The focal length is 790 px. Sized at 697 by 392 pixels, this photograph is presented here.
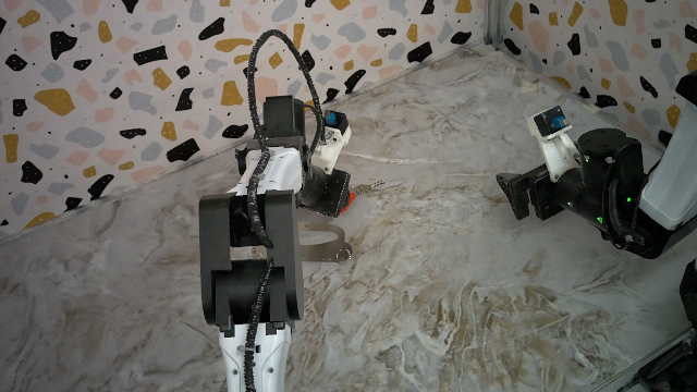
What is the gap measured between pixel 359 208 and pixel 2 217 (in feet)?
1.852

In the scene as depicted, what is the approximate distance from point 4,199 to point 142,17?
35.7 cm

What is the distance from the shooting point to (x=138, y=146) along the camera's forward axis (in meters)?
1.309

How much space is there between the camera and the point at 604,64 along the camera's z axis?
1382 mm

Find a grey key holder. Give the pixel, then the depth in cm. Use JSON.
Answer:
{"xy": [337, 252], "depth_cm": 114.7}

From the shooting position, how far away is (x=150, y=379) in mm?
1009

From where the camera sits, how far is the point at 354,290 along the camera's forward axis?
109.3 centimetres

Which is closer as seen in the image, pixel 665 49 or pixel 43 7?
pixel 43 7

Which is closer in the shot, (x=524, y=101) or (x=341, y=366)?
(x=341, y=366)

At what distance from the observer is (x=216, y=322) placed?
2.390ft

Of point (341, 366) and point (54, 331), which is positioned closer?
point (341, 366)

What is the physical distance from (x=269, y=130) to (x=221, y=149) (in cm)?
37.5

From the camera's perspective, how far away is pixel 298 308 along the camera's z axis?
744 millimetres

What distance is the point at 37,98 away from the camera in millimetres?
1168

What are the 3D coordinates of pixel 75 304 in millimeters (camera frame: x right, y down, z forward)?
(-388, 154, 1116)

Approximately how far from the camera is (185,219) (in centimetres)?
123.1

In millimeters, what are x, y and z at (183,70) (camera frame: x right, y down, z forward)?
(-268, -205, 1278)

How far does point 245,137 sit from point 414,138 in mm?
301
